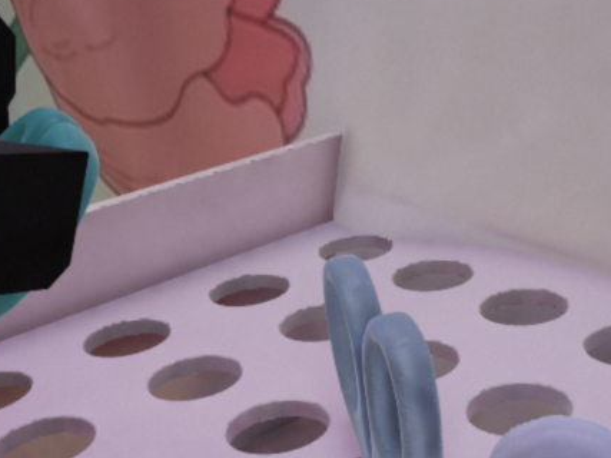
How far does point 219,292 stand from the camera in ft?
1.163

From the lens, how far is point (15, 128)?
8.12 inches

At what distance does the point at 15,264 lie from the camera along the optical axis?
6.14 inches

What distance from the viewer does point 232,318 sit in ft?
1.070

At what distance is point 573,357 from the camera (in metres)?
0.274

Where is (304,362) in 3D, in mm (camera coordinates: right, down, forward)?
(0, 37, 292)

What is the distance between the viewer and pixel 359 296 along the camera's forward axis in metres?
0.226

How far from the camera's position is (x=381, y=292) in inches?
12.98

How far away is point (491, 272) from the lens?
13.12 inches

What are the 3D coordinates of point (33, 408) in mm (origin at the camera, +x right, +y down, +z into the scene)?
(-71, 48, 288)

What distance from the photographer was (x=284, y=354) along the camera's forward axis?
29.8 centimetres

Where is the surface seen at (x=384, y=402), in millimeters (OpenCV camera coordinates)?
(16, 36, 218)
